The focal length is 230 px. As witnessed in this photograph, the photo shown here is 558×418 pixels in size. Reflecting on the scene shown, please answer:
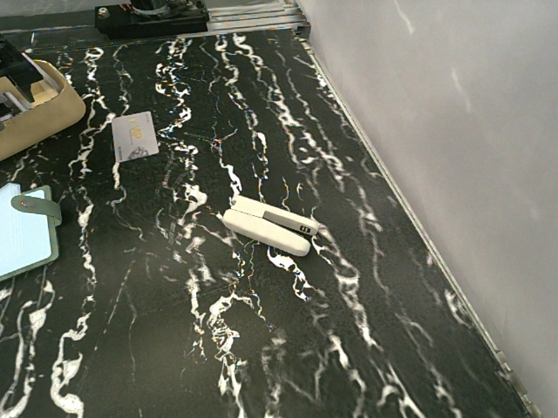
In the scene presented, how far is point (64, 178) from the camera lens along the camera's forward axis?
1.037 ft

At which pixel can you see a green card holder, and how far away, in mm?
[0, 240], 255 mm

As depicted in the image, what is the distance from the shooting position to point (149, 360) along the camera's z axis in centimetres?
22.8

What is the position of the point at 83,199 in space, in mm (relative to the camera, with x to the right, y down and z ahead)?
(-239, -12, 303)

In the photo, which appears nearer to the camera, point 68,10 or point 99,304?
point 99,304

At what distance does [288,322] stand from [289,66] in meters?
0.431

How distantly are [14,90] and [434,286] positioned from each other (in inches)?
24.63

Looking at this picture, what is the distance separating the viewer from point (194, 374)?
22.3cm

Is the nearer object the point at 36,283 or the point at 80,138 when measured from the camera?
the point at 36,283

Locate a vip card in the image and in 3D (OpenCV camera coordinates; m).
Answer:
(139, 135), at (-0.199, -0.107, 0.349)

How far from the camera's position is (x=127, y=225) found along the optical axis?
28.9cm

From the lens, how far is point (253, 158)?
0.337 meters

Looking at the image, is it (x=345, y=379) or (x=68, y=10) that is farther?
(x=68, y=10)

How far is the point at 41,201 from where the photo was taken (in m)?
0.269

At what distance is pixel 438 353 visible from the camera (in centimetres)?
23.0

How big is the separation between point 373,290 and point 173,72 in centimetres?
46.6

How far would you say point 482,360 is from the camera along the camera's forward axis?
0.227 m

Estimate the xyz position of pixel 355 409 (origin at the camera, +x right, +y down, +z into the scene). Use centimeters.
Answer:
(7.2, 18.6, 21.1)

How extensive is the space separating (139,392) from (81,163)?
286mm
